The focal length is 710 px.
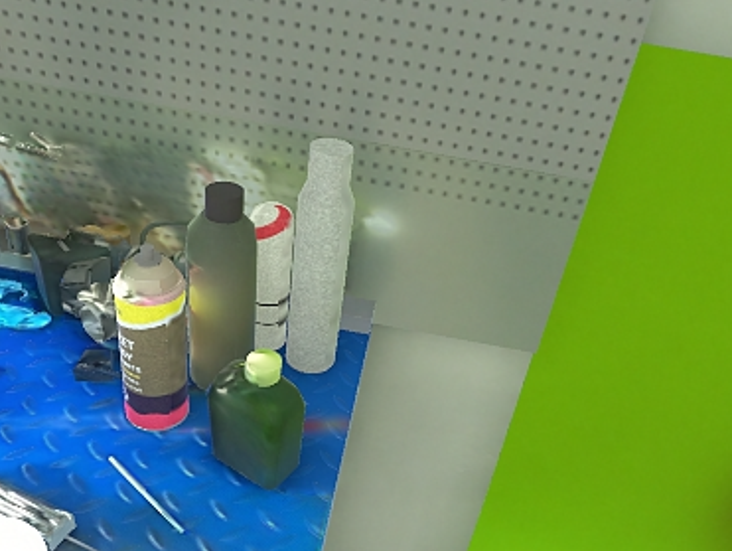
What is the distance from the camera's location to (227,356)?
764 millimetres

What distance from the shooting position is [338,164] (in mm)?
707

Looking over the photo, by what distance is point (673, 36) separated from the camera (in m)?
0.720

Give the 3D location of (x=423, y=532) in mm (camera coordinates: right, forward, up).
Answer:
(96, 1175, -431)

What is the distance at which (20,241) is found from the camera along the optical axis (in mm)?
900

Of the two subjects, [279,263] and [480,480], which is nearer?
[279,263]

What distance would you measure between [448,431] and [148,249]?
22.49 inches

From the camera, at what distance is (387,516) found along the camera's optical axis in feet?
3.827

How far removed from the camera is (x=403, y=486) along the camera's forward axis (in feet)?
3.686

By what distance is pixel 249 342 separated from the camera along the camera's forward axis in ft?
2.560

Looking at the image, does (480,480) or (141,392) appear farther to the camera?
(480,480)

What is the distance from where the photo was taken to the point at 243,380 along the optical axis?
2.141ft

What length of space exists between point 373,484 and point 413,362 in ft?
0.865

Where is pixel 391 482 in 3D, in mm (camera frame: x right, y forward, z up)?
(41, 1122, -331)

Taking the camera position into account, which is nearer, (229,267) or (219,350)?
(229,267)

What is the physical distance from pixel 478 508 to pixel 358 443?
22.8 centimetres

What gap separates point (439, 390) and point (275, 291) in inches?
12.47
